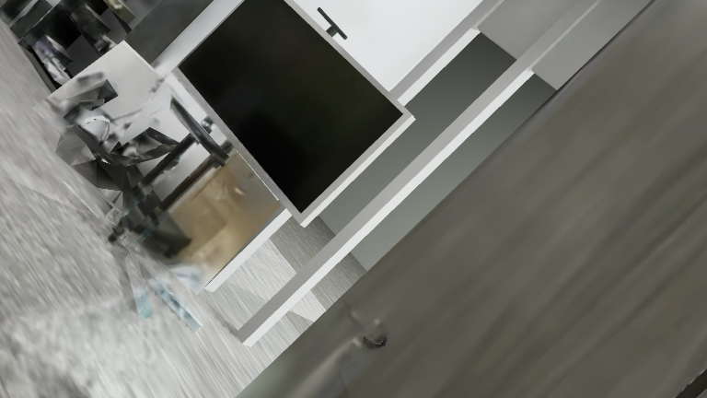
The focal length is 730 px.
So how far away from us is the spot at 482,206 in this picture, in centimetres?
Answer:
Looks like 134.1 cm.
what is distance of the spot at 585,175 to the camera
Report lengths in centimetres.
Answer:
The depth is 128.7 cm.
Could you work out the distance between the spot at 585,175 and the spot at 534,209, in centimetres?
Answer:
Roughly 10.5 cm.
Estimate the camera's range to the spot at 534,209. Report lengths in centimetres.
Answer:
Looks like 130.1 cm.
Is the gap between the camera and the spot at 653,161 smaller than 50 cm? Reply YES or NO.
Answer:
NO
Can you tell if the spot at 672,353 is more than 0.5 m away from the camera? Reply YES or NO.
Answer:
YES
